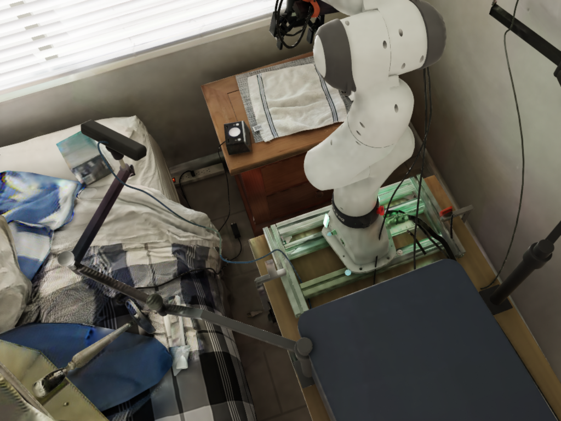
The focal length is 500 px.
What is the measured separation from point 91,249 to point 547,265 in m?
1.484

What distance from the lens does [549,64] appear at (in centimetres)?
136.7

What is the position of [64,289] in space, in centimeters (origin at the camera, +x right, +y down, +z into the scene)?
(-63.6, 23.2, 147.5)

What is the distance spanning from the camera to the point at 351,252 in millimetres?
1317

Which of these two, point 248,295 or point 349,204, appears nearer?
point 349,204

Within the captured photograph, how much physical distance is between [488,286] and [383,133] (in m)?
0.708

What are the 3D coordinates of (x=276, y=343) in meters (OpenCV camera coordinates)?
(-0.008, 0.286, 1.076)

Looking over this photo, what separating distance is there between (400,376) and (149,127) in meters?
1.550

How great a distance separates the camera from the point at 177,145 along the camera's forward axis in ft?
7.528

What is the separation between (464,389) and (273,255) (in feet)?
1.992

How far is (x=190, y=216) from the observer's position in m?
1.659

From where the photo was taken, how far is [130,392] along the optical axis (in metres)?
1.316

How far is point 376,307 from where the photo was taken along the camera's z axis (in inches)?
42.36

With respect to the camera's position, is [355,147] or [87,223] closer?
[355,147]

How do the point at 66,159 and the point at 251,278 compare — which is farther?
the point at 251,278

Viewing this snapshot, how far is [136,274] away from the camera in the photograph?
149.5 cm

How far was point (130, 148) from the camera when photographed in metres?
1.155

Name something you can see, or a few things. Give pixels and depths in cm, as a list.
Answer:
- grey woven placemat (244,87): 188.0 cm
- wooden drawer (276,177): 189.5 cm
- white striped cloth towel (273,101): 182.1 cm
